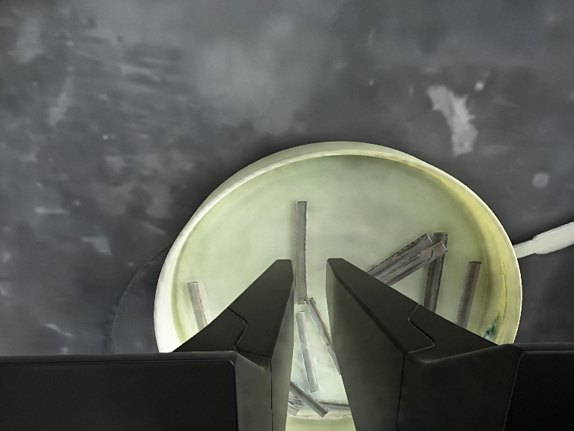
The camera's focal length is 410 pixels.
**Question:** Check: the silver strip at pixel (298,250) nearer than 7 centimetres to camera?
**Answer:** No

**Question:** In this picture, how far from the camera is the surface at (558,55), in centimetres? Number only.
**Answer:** 11.1

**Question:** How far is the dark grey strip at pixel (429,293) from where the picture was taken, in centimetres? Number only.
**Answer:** 13.3

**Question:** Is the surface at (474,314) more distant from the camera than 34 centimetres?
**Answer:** No

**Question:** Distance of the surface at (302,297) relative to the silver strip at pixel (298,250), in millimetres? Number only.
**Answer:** 17

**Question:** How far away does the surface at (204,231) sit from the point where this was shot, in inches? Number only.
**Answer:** 4.9

